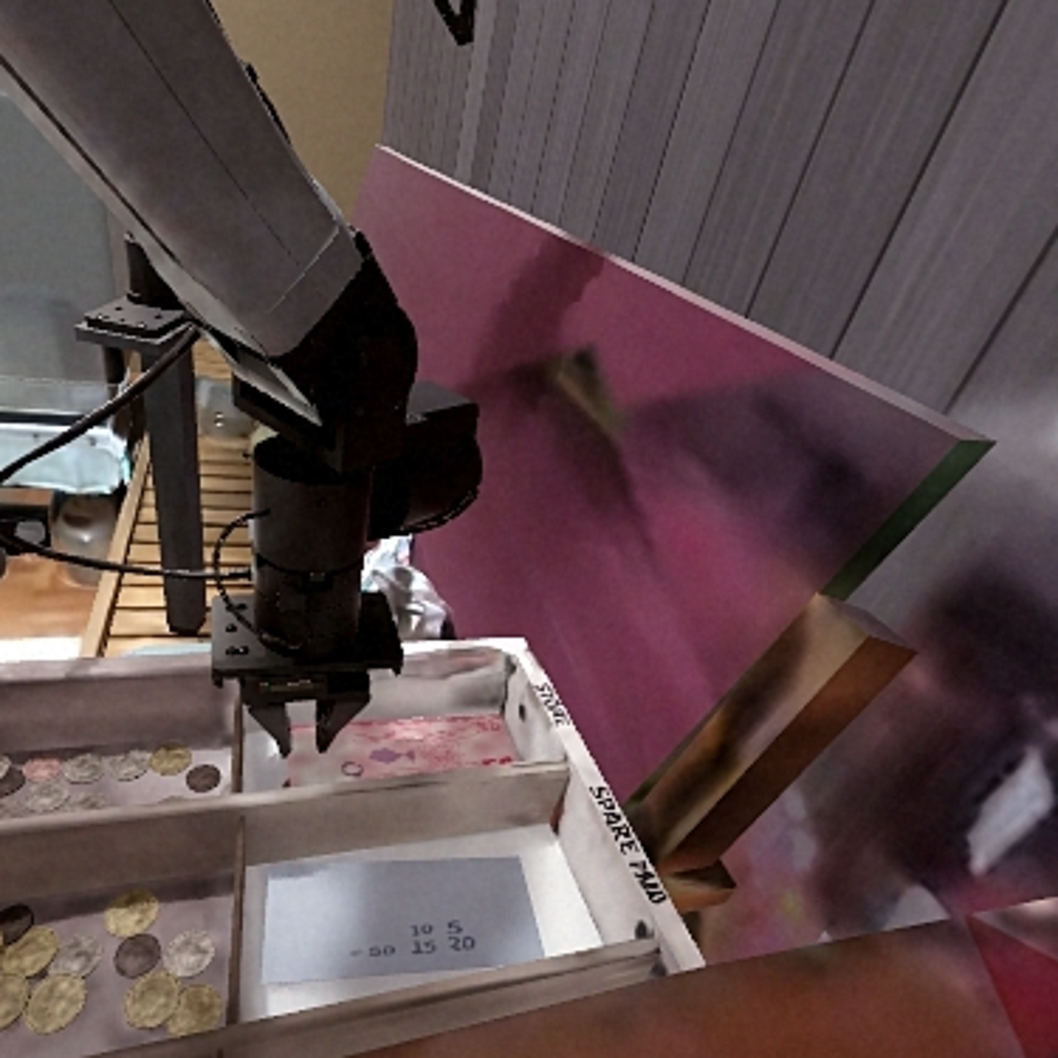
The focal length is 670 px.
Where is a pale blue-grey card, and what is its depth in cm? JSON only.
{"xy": [447, 912], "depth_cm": 37.2}
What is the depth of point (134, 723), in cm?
42.6
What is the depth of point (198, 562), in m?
0.911
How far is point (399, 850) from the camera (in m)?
0.403
